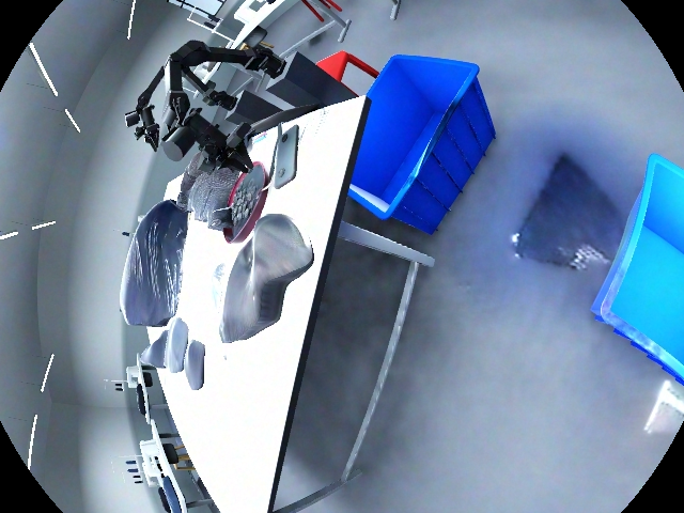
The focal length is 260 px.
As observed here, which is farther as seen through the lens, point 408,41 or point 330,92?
point 408,41

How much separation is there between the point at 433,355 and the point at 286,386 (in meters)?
0.741

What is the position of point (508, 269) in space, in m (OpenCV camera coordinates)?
(0.629, 0.051, 0.851)

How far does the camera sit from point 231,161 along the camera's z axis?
592 mm

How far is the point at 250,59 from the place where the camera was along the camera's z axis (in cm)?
67.0

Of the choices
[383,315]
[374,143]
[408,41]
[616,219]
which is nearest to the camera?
[616,219]

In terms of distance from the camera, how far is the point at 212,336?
0.754 meters

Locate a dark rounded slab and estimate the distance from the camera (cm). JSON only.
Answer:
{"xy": [288, 159], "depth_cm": 57.6}

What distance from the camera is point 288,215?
54.8 cm

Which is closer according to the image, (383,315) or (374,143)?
(374,143)

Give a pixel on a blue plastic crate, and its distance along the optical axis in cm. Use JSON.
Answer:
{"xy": [409, 118], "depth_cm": 110.4}

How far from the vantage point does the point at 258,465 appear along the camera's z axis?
501 millimetres

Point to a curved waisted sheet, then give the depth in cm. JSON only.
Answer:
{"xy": [269, 248], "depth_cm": 48.5}

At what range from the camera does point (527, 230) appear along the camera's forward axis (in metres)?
0.815

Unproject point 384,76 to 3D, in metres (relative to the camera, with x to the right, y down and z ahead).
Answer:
(0.177, -0.755, 0.906)

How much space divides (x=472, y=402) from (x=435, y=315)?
15.87 inches

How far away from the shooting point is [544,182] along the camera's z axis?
777 mm

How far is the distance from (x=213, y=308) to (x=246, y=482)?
0.567 metres

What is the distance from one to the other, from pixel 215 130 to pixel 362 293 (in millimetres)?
1006

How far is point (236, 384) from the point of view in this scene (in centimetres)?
60.5
